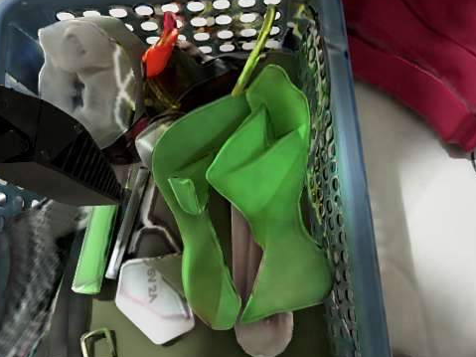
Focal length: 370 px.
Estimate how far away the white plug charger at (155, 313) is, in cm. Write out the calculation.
Actual size ~ 5.2 cm
Edge pixels: (145, 257), (162, 344)
Size in pixels = sqrt((162 - 145)**2 + (344 - 257)**2) = 89 px
Distance = focal length * actual size / size in pixels = 370 * 5.2 / 89 = 21.6 cm
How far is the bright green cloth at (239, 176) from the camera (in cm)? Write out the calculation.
Actual size ~ 13.0 cm
Edge pixels: (218, 96), (277, 313)
Size in pixels = sqrt((277 - 218)**2 + (313 - 96)**2) = 225 px
Distance = focal length * actual size / size in pixels = 370 * 13.0 / 225 = 21.4 cm
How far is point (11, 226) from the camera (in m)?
0.215
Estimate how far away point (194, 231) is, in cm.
20.7
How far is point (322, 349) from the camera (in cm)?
23.0
